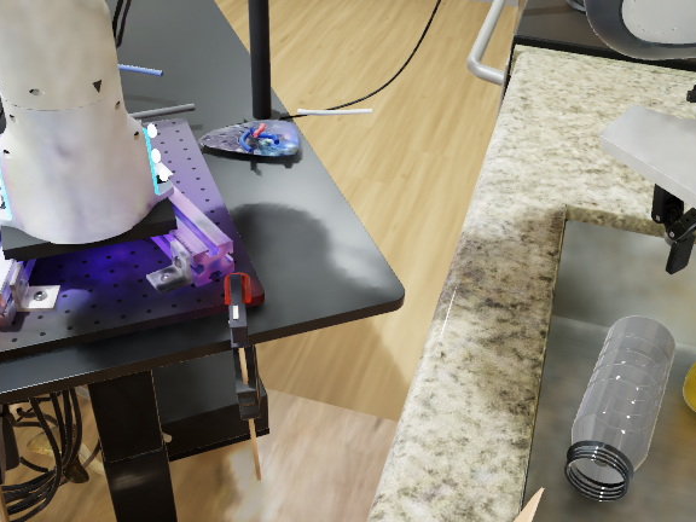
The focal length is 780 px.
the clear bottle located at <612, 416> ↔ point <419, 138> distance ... 200.7 centimeters
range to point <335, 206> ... 97.7 centimeters
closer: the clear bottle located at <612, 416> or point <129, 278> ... The clear bottle located at <612, 416>
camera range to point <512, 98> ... 97.1 centimeters
